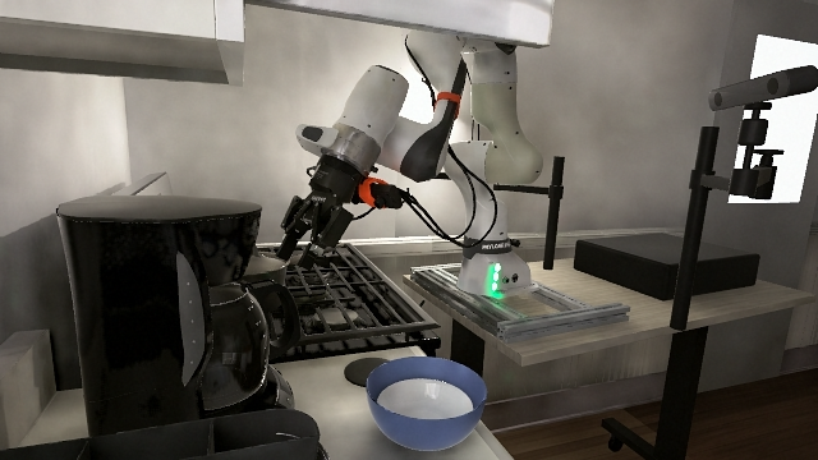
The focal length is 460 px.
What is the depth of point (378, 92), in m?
0.721
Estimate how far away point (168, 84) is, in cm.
142.0
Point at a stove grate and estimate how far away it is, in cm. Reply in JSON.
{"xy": [303, 341], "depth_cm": 85.6}
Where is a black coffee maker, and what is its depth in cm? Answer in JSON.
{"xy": [125, 260], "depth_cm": 49.7}
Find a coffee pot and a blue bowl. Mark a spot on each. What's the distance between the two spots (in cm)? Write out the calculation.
Coffee pot: pixel (234, 366), depth ≈ 58.9 cm
Blue bowl: pixel (454, 431), depth ≈ 58.1 cm
Offset in the image plane ≈ 29.1 cm
Depth offset = 58.9 - 58.1 = 0.8 cm
Distance = √(offset in the image plane² + depth offset²) = √(29.1² + 0.8²) = 29.1 cm
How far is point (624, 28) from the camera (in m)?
1.947
